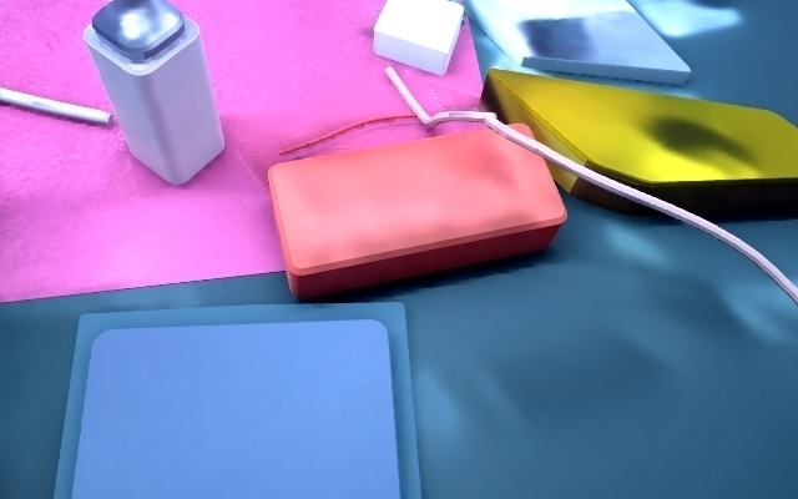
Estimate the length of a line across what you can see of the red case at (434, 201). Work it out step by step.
Real size ≈ 17.5 cm
Edge pixels: (278, 233), (552, 178)
Size in the image = sqrt((552 - 278)^2 + (233 - 178)^2) = 279 px
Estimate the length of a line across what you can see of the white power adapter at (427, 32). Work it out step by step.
Real size ≈ 6.0 cm
Edge pixels: (379, 16), (456, 42)
Size in the image = sqrt((456 - 379)^2 + (42 - 16)^2) = 81 px
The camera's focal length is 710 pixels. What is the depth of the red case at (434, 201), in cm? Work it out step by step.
Depth = focal length * real size / size in the image = 710 * 17.5 / 279 = 44.5 cm
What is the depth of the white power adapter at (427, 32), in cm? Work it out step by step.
Depth = focal length * real size / size in the image = 710 * 6.0 / 81 = 52.6 cm
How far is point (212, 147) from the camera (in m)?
0.471
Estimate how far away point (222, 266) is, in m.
0.445
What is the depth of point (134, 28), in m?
0.377
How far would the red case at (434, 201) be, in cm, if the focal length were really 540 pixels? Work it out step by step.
Depth = focal length * real size / size in the image = 540 * 17.5 / 279 = 33.9 cm
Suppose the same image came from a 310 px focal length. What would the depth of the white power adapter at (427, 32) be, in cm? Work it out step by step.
Depth = focal length * real size / size in the image = 310 * 6.0 / 81 = 23.0 cm
